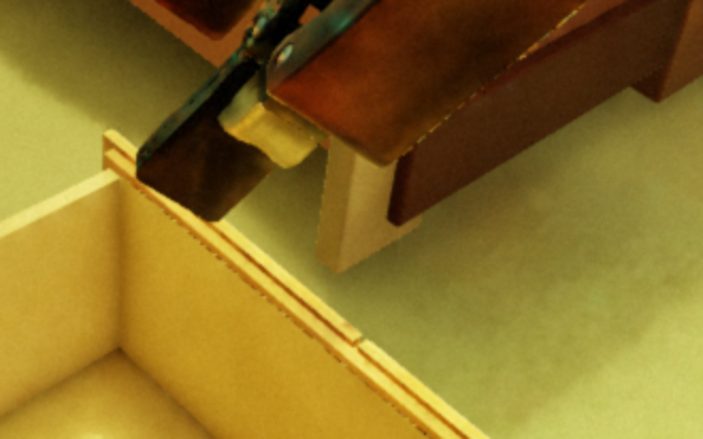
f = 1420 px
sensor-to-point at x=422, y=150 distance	4.4 feet.
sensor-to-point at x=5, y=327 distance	2.2 feet.
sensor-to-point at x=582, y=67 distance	4.9 feet.
